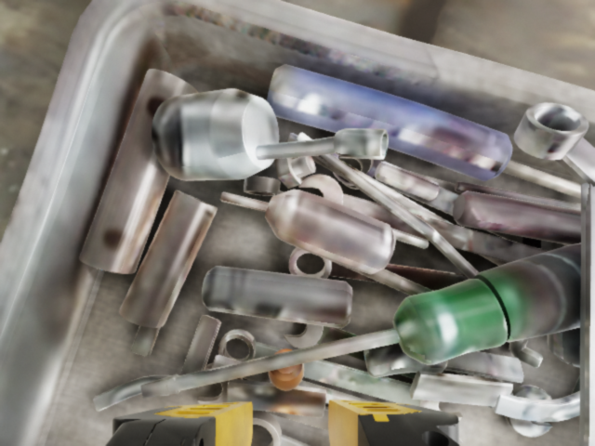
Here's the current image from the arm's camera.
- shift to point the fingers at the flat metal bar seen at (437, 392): 64 mm to the right, 7 mm up
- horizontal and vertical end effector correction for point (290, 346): 1 mm to the left, 22 mm up
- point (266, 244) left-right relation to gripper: Left
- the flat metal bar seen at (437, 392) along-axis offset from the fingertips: 9 mm
